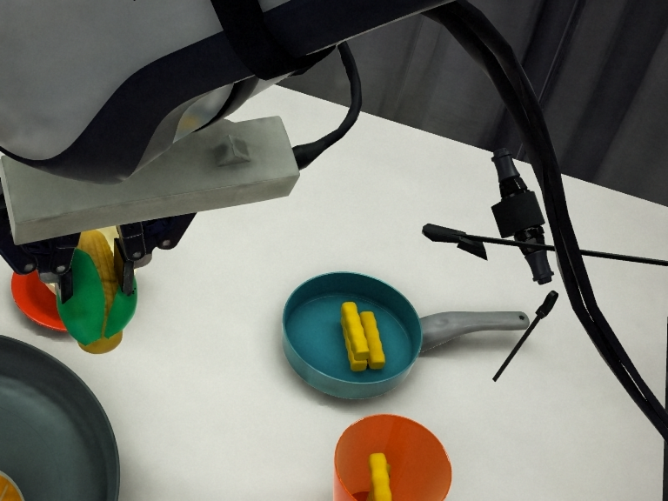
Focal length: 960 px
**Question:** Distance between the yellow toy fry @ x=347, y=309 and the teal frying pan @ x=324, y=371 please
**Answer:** Approximately 5.5 centimetres.

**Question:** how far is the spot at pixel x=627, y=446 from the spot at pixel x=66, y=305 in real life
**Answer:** Approximately 45.4 centimetres.

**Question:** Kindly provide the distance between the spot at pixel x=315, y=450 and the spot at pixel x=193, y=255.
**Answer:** Approximately 21.4 centimetres.

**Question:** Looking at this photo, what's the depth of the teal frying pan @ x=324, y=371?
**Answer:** Approximately 76.4 centimetres.

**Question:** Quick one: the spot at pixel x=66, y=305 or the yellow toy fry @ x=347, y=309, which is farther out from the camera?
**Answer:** The yellow toy fry @ x=347, y=309.

